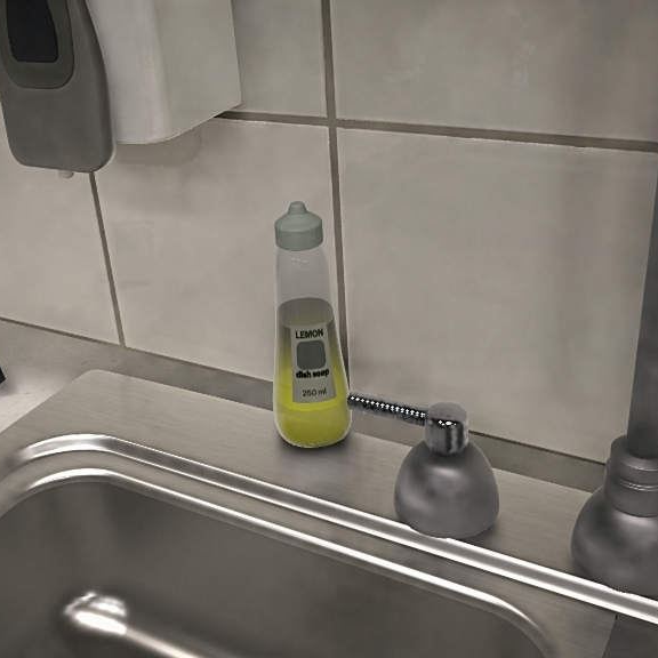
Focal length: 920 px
- How distant is the yellow dish soap bottle at (x=302, y=408) from the dispenser at (x=71, y=70)?
- The Euclidean distance from the dispenser at (x=71, y=70) to the yellow dish soap bottle at (x=302, y=408) measures 0.245 meters.
- Which one is farther, camera-wise: the faucet handle at (x=451, y=440) or the yellow dish soap bottle at (x=302, y=408)?
- Seen from the camera, of the faucet handle at (x=451, y=440) and the yellow dish soap bottle at (x=302, y=408) the further one is the yellow dish soap bottle.
- the yellow dish soap bottle at (x=302, y=408) broader than 0.03 meters
- yes
